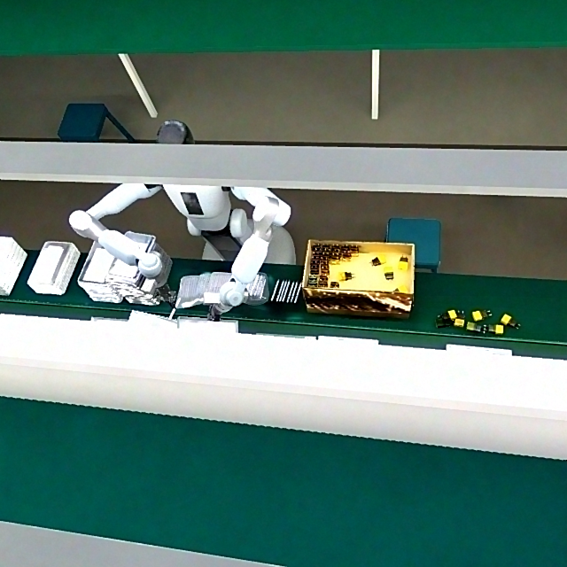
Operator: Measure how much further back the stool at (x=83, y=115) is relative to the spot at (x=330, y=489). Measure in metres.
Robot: approx. 1.45 metres
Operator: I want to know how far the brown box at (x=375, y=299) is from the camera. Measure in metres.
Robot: approx. 2.30 metres
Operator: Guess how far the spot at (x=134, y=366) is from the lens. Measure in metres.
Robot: approx. 1.95 metres
